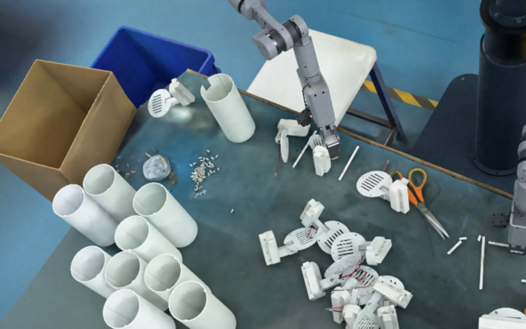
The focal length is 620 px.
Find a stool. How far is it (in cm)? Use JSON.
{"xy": [355, 62], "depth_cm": 195.7}
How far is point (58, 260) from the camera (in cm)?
161.0
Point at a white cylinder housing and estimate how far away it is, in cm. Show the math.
Location: (192, 295)
Endpoints: (188, 327), (215, 296)
Span in pixels = √((215 − 188)² + (327 − 296)²) = 41 px
Actual span ≈ 8.4 cm
Depth = focal length × actual span / span in pixels = 620 × 8.4 / 41 = 127.0 cm
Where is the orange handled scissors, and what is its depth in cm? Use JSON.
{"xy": [435, 225], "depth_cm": 137.6}
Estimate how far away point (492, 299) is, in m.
1.276
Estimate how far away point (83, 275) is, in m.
1.401
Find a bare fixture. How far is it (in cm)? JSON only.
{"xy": [350, 282], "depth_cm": 132.1}
